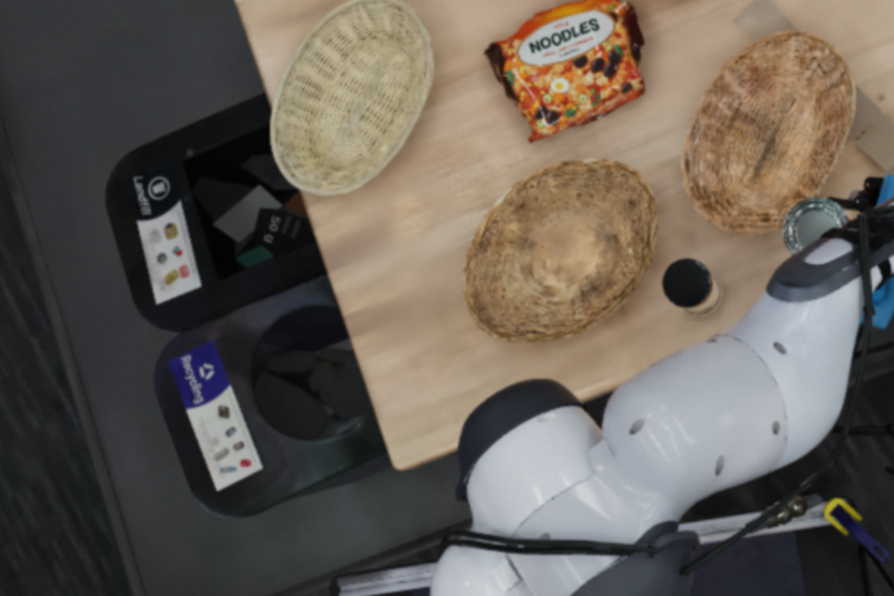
For a 0.3 ft opening, is the orange packet narrow enough? (Y/N) N
For the brown basket @ <828, 141>, is its width over 0.3 ft? (Y/N) Y
Determine the distance from the brown basket @ <828, 141> to the pale yellow basket @ <342, 178>. Use feet. A rough figure will do. 2
